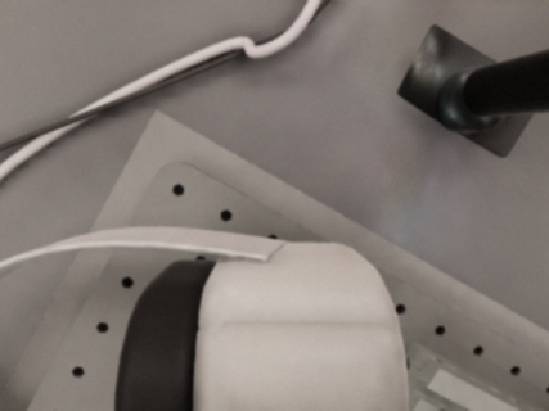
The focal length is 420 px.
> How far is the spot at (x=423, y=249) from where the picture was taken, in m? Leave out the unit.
0.23
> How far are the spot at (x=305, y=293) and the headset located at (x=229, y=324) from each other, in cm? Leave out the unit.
2
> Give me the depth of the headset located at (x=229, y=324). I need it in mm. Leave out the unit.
106
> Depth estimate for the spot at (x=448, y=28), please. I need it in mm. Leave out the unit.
211
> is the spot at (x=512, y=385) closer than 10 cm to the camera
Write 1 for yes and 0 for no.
0
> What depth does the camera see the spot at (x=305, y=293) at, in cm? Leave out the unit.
11
